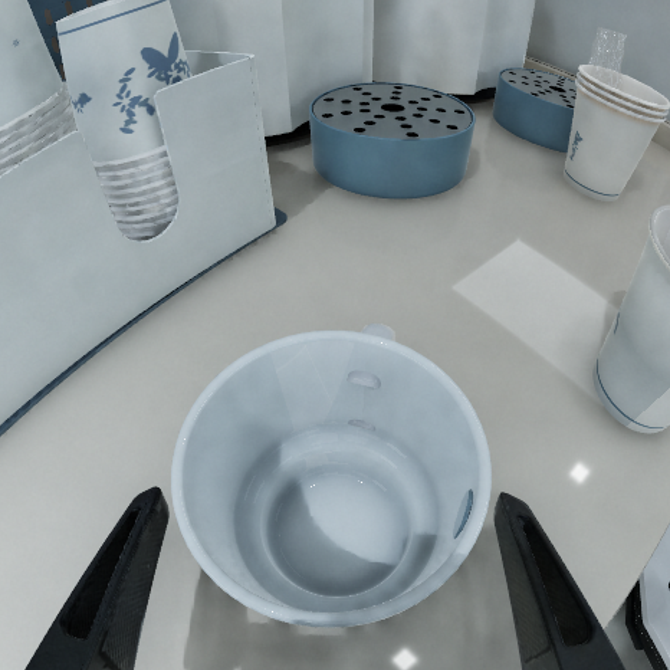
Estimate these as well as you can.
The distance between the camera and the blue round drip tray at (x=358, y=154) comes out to 10.4 in.
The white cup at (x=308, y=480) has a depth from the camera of 6.3 in.
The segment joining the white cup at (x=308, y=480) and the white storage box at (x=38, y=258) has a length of 5.9 in.
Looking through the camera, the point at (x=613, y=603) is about 4.9 in away.
